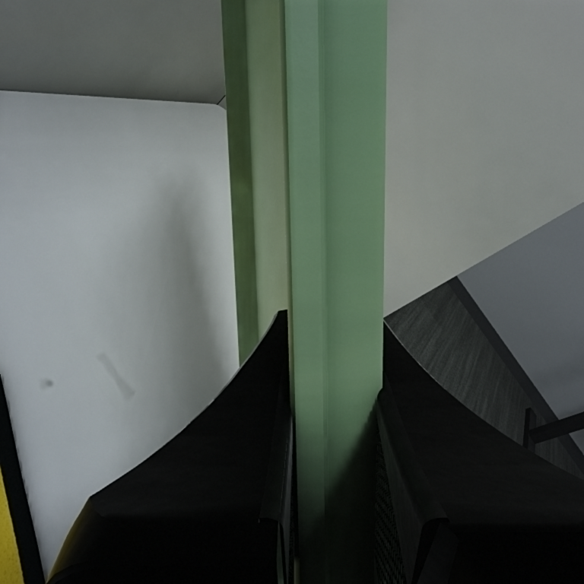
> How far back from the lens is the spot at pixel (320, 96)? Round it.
6 cm
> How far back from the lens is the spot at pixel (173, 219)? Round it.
50 cm
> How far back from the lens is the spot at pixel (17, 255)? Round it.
35 cm
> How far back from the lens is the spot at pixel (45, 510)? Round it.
28 cm
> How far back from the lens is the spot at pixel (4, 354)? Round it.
31 cm
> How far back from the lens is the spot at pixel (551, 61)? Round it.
51 cm
